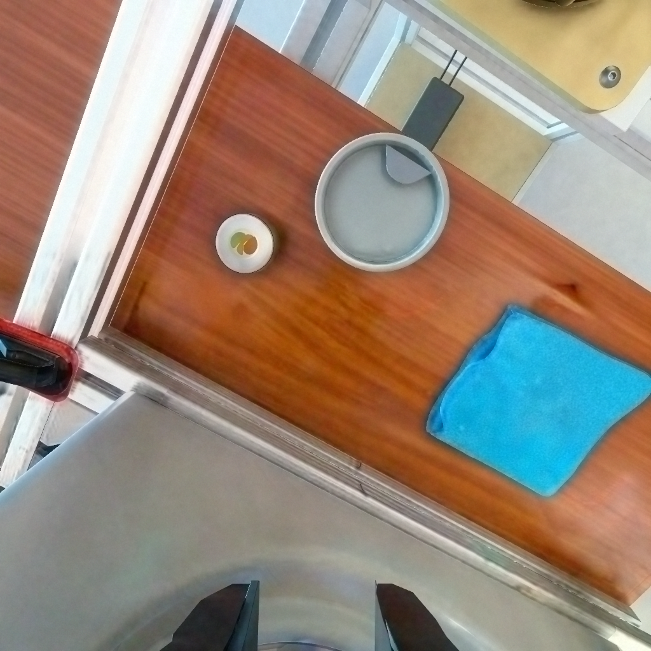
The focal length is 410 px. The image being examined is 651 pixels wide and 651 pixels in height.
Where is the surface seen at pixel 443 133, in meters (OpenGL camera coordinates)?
(0.226, 0.367, -0.789)

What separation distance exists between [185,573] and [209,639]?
0.071 m

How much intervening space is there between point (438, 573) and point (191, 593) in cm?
15.5

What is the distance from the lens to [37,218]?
0.268 metres

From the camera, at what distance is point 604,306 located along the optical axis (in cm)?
26.5

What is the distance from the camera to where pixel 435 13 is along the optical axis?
191 mm

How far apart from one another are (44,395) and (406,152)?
0.255 m

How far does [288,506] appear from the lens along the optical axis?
23.5cm

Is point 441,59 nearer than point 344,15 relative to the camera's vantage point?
No

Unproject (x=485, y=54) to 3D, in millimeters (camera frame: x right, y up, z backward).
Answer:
(84, 143, -217)

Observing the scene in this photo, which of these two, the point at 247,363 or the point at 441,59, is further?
the point at 441,59

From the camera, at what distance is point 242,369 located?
0.290 metres

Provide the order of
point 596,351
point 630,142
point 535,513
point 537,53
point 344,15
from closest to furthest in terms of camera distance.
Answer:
1. point 537,53
2. point 630,142
3. point 344,15
4. point 596,351
5. point 535,513

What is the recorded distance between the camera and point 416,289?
10.54 inches

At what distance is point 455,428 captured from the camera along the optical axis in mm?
285

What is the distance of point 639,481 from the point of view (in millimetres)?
298

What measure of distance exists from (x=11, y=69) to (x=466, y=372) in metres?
0.336

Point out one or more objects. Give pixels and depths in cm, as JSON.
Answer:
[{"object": "small short cylinder", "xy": [258, 247], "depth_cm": 23.7}, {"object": "blue folded cloth", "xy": [534, 373], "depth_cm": 27.2}]
